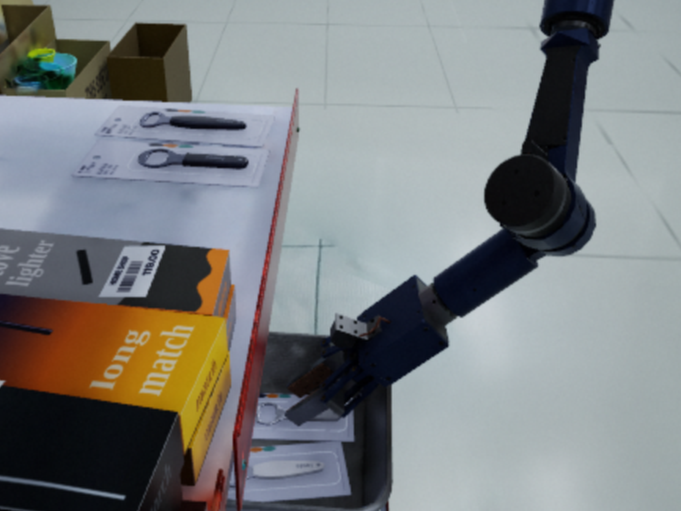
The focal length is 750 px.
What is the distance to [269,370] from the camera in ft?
2.827

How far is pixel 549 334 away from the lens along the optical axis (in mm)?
1958

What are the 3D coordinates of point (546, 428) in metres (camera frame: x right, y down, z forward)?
(0.456, 0.385, 1.686)

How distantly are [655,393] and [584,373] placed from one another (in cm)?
16.0

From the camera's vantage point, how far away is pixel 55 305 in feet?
1.286

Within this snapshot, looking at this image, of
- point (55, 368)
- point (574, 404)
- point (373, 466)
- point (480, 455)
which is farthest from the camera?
point (574, 404)

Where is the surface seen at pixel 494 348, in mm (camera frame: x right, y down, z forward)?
(386, 234, 1902)

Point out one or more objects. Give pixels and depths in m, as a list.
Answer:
- black bottle opener (134, 167): 0.637 m
- yellow-orange box (209, 415): 0.381 m
- stove lighter box (69, 272): 0.421 m

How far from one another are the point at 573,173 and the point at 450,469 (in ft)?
3.457

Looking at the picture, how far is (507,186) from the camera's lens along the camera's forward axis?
2.064ft

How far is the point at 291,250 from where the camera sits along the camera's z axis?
222.7cm

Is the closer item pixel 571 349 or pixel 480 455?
pixel 480 455

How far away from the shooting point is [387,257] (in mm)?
2220

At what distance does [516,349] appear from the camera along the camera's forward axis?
6.237 feet

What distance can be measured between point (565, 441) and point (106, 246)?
1.428 meters

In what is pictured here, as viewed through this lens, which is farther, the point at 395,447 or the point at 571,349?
the point at 571,349

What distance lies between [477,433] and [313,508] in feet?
3.520

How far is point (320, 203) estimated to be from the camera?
246.3cm
